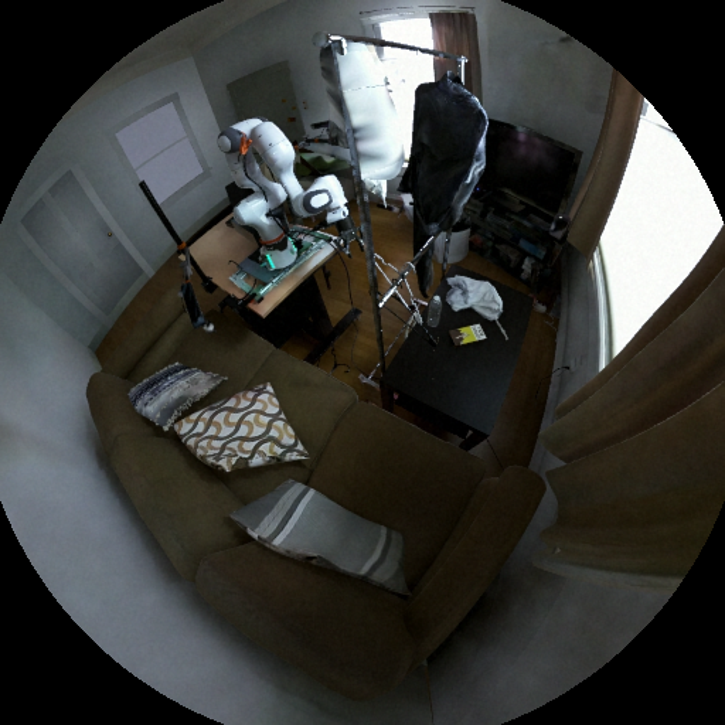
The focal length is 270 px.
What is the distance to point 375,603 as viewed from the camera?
2.013 ft

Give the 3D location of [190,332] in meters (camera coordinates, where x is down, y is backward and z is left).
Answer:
(-0.208, -1.554, 1.173)

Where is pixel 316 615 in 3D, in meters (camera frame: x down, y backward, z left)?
(0.705, -0.500, 0.128)

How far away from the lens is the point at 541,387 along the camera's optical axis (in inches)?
60.31

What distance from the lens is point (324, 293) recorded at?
2.129m

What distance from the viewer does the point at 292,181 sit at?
82.8cm

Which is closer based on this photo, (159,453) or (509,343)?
(159,453)

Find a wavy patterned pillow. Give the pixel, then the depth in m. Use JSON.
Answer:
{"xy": [252, 443], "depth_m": 0.941}

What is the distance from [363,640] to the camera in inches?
17.38

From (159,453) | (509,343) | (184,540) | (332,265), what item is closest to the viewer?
(184,540)

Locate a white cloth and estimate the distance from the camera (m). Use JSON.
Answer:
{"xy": [475, 292], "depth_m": 1.339}

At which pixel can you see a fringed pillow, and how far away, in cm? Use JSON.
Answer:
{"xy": [156, 391], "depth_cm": 105.0}

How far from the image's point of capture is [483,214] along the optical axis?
191.5 cm

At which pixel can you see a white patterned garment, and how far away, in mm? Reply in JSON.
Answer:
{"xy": [371, 139], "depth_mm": 361}

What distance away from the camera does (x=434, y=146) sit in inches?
31.72

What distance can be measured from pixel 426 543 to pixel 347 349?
132.1 cm

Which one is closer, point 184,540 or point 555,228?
point 184,540

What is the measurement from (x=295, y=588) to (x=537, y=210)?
2.560 m

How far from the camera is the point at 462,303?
4.401 feet

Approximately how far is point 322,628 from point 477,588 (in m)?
0.467

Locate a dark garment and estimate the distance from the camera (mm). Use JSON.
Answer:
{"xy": [460, 118], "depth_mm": 616}

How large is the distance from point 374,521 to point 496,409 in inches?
27.74

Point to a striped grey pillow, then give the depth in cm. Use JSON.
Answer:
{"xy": [316, 523], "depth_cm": 82.4}
